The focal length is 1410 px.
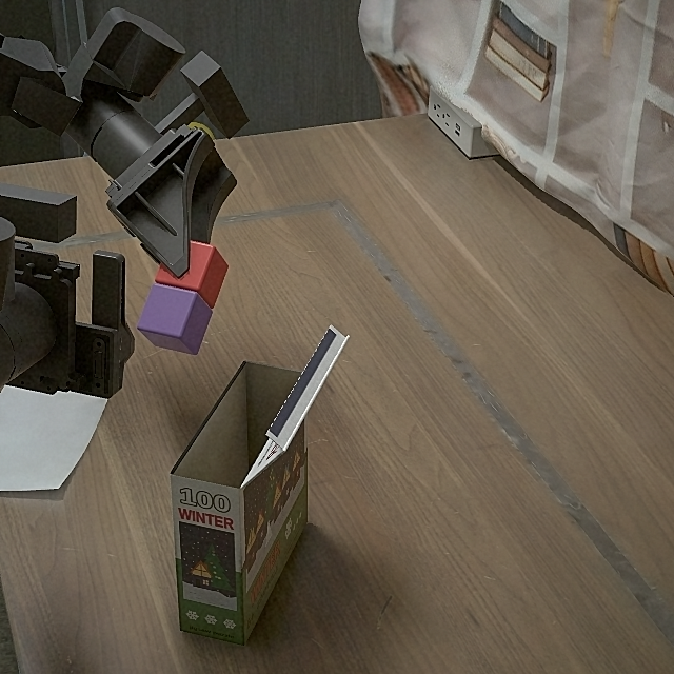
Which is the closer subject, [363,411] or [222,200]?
[222,200]

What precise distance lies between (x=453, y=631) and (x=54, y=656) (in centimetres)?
30.0

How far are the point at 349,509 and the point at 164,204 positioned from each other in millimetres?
299

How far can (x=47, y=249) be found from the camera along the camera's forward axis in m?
1.57

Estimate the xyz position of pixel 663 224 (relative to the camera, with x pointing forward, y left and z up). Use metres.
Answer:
(1.451, -0.337, 0.116)

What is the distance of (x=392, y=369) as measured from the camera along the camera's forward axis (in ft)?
4.50

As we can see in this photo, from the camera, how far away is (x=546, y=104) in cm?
161.9

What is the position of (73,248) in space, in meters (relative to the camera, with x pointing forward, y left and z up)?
(1.569, 0.294, 0.099)

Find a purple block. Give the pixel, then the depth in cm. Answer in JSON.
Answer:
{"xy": [184, 324], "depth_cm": 111.4}

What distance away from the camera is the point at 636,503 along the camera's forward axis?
1202mm

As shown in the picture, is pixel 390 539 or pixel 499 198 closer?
pixel 390 539

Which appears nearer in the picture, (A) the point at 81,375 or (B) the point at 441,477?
(A) the point at 81,375

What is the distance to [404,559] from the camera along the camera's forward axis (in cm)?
113.9

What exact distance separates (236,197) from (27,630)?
73.4cm

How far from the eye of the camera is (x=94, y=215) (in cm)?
163.6

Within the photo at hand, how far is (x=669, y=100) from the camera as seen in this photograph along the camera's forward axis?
1.39m

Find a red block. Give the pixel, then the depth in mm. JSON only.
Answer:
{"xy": [203, 256], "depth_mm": 1132}

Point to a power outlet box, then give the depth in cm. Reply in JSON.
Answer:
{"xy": [445, 113], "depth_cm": 181.7}

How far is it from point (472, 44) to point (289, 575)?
0.88 meters

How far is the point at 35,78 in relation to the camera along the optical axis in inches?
45.52
